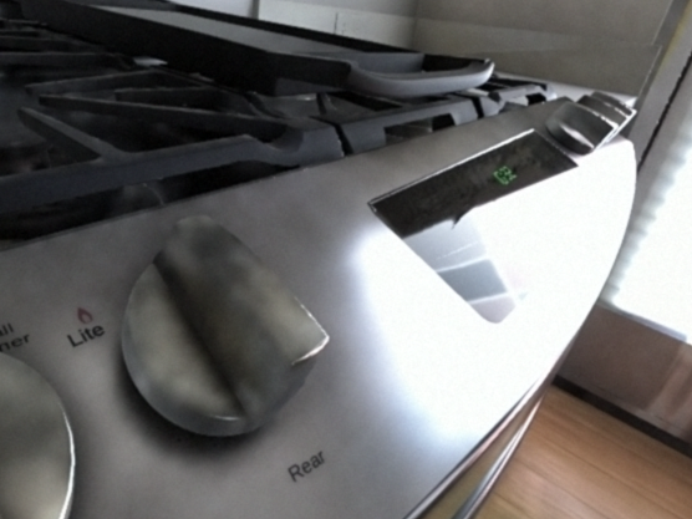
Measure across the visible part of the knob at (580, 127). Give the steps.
Real size ≈ 5.3 cm
Opposite edges: (555, 111), (602, 142)
Size in pixels = √((602 - 555)² + (142 - 111)²) = 56 px
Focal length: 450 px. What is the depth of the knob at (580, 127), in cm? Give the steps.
Distance from the camera = focal length × real size / size in pixels = 450 × 5.3 / 56 = 42.6 cm
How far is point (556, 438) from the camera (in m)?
1.273
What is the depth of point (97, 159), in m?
0.170
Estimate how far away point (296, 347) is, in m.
0.100
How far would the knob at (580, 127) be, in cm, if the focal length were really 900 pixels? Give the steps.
Distance from the camera = focal length × real size / size in pixels = 900 × 5.3 / 56 = 85.2 cm
